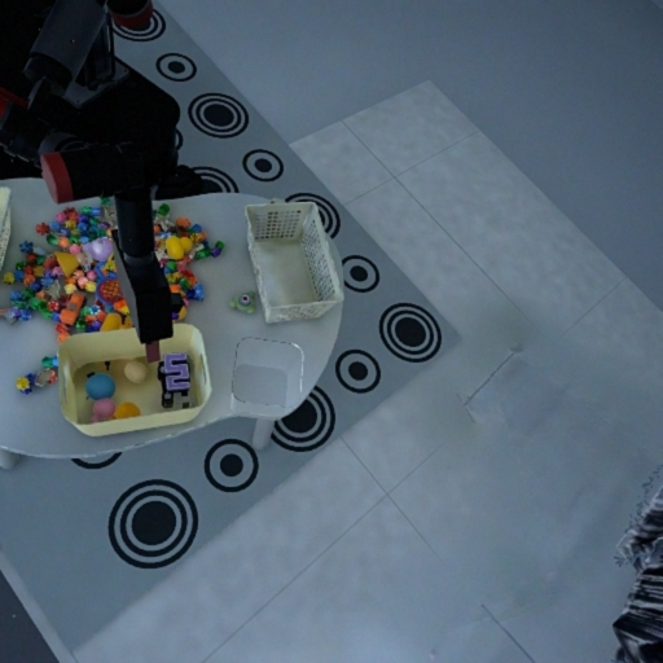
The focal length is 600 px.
The depth of the clear plastic box @ (x=262, y=364) is 1.16 meters.
Of the pair the purple number toy @ (x=174, y=376) and the cream mesh basket @ (x=288, y=269), the one farther out is the cream mesh basket.
The estimated depth of the yellow triangular toy @ (x=67, y=263) from the camera is 1.14 meters.
